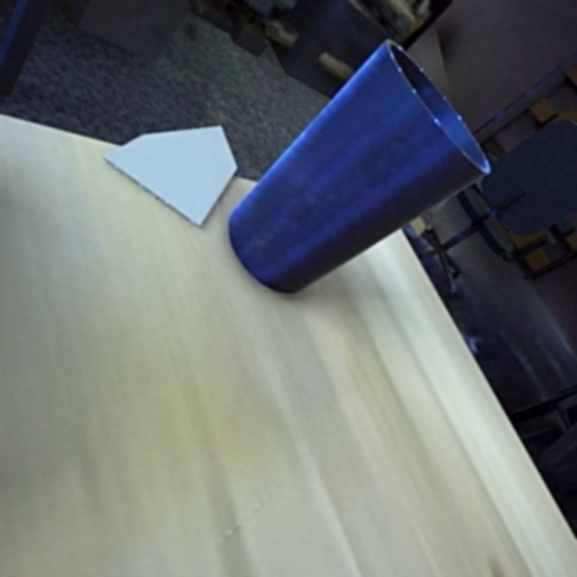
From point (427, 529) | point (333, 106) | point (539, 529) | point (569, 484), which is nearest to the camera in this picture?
point (333, 106)

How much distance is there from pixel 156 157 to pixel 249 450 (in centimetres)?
13.9

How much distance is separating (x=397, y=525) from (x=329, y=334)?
9.4cm

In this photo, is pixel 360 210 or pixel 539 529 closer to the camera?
pixel 360 210

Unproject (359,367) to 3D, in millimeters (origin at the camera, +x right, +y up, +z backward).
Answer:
(38, -43, -242)

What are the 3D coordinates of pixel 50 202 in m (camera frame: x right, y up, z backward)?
(-0.085, 0.031, -0.160)

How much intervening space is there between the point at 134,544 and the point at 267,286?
0.124m

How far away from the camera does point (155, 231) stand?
189 millimetres

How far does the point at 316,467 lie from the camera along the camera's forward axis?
18.3 cm

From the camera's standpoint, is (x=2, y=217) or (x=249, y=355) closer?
(x=2, y=217)

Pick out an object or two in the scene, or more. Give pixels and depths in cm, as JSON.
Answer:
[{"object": "paper slip", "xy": [182, 160], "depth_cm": 22.4}]

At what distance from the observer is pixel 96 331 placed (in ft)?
0.481

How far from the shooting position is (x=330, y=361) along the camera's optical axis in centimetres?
22.7

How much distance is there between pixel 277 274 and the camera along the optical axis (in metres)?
0.211

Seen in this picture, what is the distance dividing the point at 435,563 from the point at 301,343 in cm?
11.6

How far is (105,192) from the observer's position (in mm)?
180

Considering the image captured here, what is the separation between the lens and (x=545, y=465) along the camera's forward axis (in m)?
1.142

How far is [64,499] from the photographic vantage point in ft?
0.380
